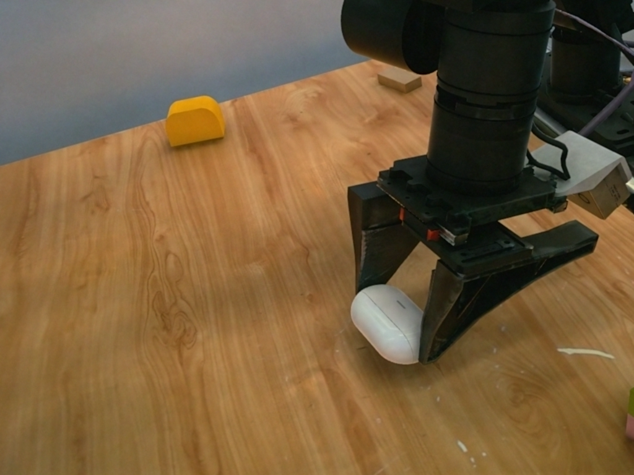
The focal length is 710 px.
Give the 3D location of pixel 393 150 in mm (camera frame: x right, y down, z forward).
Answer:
(76, -87, 706)

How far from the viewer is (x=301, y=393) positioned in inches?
18.58

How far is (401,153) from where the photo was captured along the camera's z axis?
698mm

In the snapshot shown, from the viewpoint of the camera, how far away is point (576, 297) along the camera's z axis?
495 mm

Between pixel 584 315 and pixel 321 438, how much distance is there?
197 millimetres

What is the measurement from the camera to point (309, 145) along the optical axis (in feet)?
2.450

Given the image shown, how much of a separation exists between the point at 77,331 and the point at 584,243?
388mm

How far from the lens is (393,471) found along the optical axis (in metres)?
0.410

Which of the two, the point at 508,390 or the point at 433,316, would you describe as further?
the point at 508,390

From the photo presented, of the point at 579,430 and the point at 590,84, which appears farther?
the point at 590,84

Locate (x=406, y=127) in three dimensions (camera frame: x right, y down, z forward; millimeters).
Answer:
(93, -115, 740)

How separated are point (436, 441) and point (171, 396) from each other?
186 millimetres

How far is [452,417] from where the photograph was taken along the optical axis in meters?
0.433

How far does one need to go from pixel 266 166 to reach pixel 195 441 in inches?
13.42

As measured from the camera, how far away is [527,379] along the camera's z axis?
1.463 ft

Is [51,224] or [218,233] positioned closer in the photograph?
[218,233]

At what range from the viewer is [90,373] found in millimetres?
526
